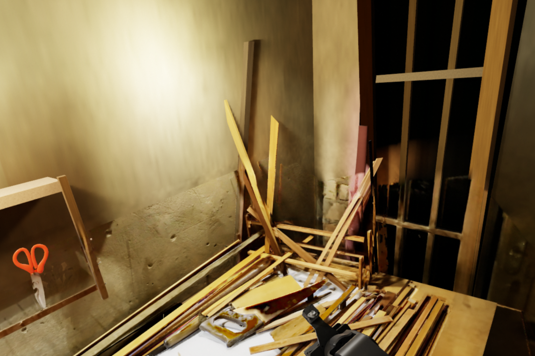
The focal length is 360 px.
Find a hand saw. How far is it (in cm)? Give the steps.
Location: (266, 311)
Endpoints: (213, 335), (316, 282)
Size in pixels = √((316 - 213)² + (335 - 282)²) = 116 px
Physical size ≈ 38.7 cm
Distance = focal length · physical size / size in pixels = 360 · 38.7 / 116 = 120.1 cm
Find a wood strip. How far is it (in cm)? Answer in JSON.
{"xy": [385, 340], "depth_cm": 95.8}
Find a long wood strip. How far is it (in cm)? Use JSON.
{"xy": [263, 348], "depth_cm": 94.9}
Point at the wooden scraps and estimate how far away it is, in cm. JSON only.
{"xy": [338, 266], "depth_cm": 135.6}
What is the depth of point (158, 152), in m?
1.070
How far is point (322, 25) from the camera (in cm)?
154.8
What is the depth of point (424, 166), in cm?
155.5
